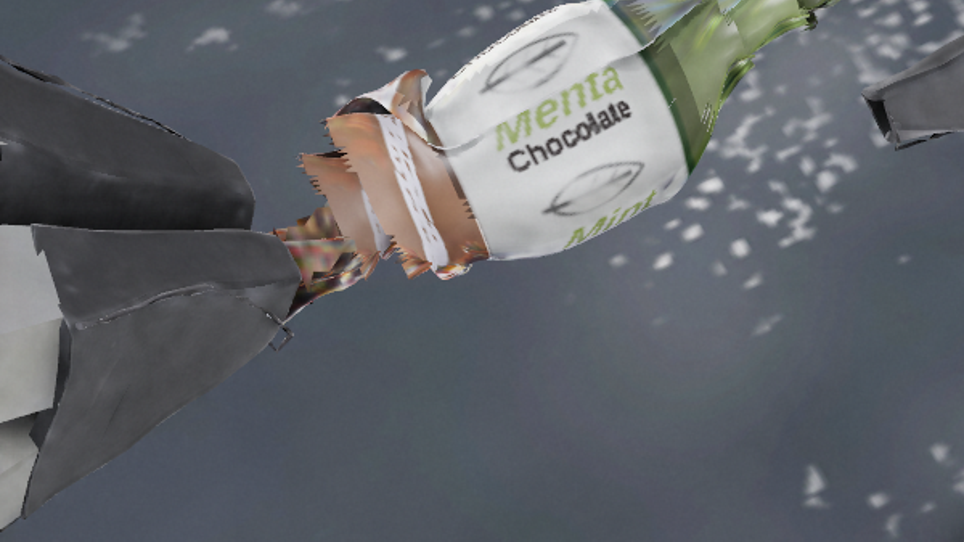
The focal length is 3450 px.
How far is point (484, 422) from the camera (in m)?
0.444
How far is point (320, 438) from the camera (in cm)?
44.5
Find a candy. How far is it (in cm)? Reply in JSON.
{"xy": [473, 174], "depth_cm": 29.7}
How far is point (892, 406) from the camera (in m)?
0.442
